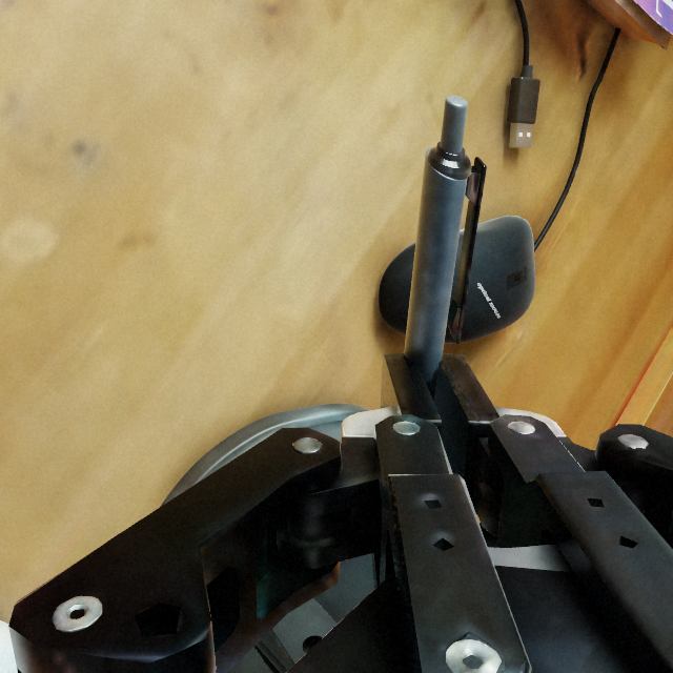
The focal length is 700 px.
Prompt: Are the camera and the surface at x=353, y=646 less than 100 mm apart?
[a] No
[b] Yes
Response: [b] Yes

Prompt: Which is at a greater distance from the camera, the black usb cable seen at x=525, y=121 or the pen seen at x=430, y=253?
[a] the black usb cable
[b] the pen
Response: [a] the black usb cable

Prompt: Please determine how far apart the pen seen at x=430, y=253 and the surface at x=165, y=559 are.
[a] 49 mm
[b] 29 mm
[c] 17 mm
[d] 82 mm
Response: [d] 82 mm

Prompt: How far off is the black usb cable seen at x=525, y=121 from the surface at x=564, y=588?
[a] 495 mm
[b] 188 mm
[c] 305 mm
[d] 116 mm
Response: [c] 305 mm

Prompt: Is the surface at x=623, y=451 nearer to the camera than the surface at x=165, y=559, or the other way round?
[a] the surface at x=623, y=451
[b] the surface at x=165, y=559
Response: [b] the surface at x=165, y=559

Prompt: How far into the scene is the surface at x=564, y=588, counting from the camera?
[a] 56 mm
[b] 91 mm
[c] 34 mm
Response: [b] 91 mm

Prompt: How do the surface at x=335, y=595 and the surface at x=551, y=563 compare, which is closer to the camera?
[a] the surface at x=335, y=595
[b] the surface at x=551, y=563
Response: [b] the surface at x=551, y=563

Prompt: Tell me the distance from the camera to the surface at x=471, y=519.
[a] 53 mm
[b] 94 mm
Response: [b] 94 mm

